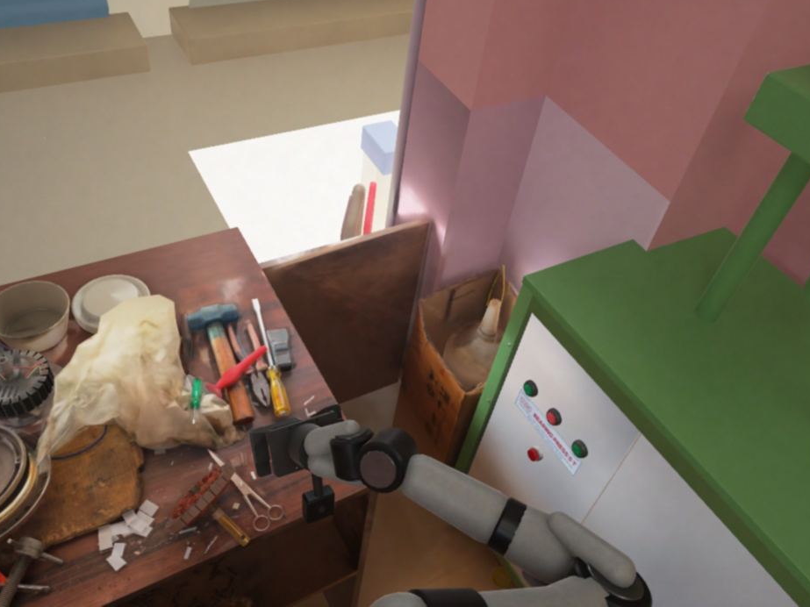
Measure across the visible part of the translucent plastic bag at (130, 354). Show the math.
Actual size: about 25.8 cm
Endpoints: (125, 300), (139, 444)
Size in the image = sqrt((139 - 125)^2 + (444 - 300)^2) = 145 px
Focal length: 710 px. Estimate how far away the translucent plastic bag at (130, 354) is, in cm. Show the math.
Distance from the camera = focal length * actual size / size in the image = 710 * 25.8 / 145 = 126.3 cm
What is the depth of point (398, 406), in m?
2.101
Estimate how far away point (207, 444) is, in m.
1.235
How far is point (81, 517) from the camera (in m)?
1.114
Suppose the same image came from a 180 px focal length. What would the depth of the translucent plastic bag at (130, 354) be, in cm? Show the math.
Distance from the camera = focal length * actual size / size in the image = 180 * 25.8 / 145 = 32.0 cm
